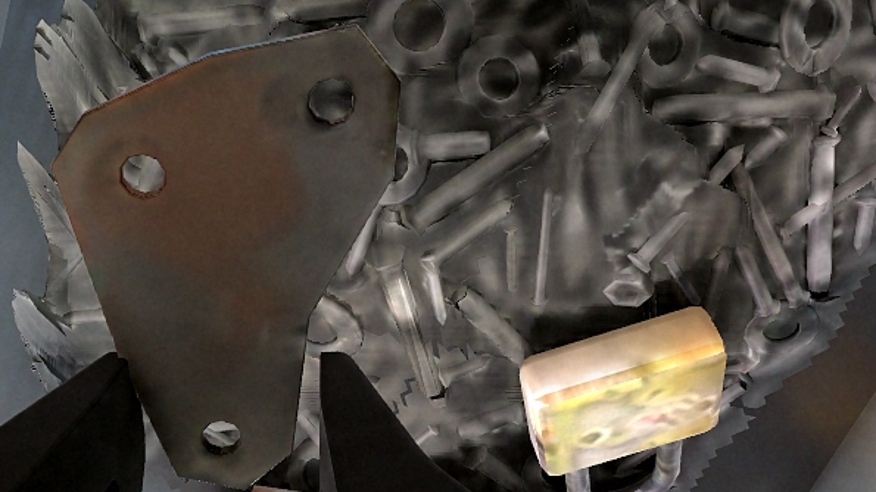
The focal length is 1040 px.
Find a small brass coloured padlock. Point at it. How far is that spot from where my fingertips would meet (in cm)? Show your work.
Where the fingertips would meet: pixel (230, 398), depth ~ 11.6 cm
Small brass coloured padlock: pixel (624, 386), depth ~ 16.1 cm
Ahead = object depth - fingertip depth = 16.1 - 11.6 = 4.5 cm
Right of the fingertips ~ 5.7 cm
Down from the fingertips ~ 0.1 cm
Total distance = sqrt(ahead**2 + right**2 + down**2) = sqrt(4.5**2 + 5.7**2 + 0.1**2) = 7.3 cm
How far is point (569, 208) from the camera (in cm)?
15.5
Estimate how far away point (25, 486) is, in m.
0.075
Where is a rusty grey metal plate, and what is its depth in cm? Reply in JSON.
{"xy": [233, 285], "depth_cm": 10.4}
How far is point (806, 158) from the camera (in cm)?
16.7
